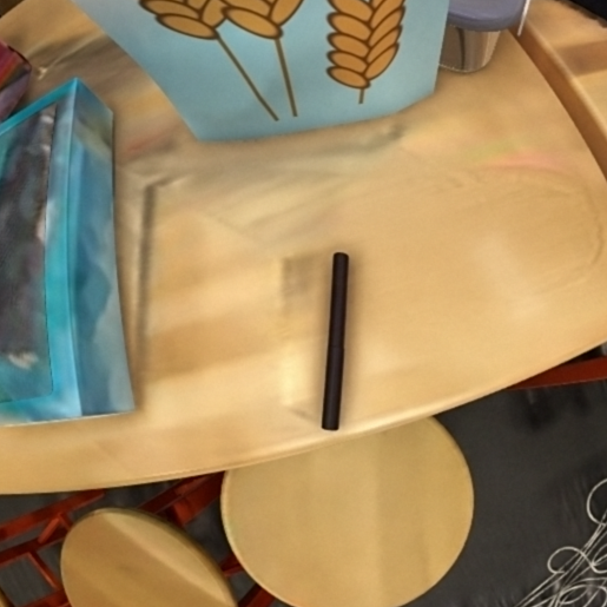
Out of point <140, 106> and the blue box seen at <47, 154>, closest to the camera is the blue box seen at <47, 154>.
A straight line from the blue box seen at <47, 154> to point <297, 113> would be 15.7 centimeters long.
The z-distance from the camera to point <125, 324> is 23.5 centimeters.
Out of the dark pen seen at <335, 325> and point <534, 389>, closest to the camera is the dark pen seen at <335, 325>.
